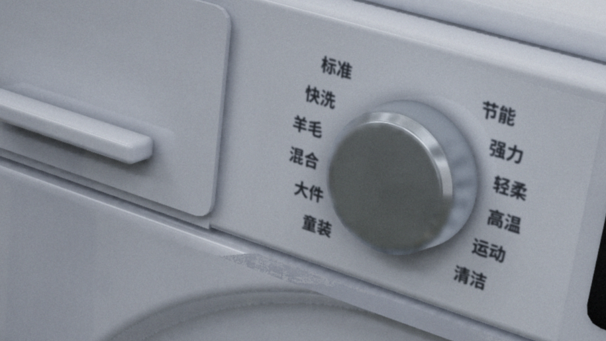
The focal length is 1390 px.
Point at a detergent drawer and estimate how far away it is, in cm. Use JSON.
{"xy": [101, 66], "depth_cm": 66.7}
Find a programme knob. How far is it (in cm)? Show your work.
Position in the image: (416, 179)
Edge pixels: (377, 105), (425, 248)
Span in the image = √((425 − 377)² + (248 − 105)²) = 151 px
Real span ≈ 6.3 cm
Depth = focal length × real span / span in the image = 1390 × 6.3 / 151 = 58.0 cm
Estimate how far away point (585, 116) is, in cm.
55.8
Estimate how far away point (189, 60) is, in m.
0.64
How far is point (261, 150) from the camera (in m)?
0.64
